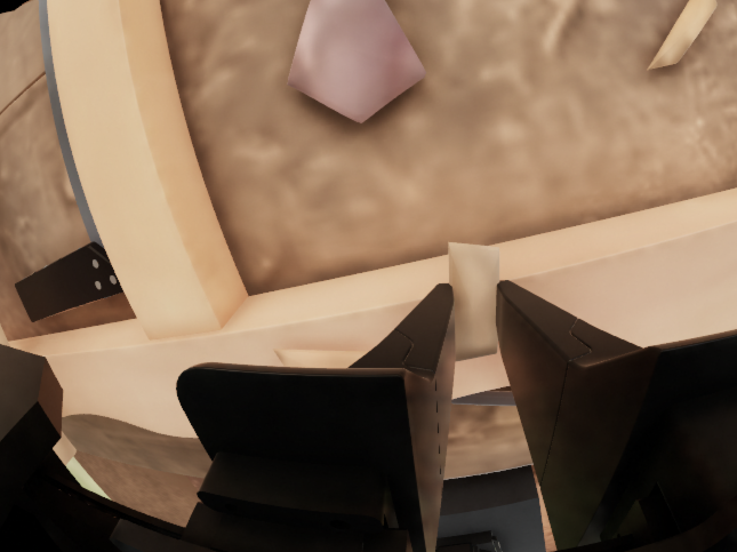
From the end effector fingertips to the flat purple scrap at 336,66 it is four inches.
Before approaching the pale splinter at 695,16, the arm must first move four inches to the right and four inches up.
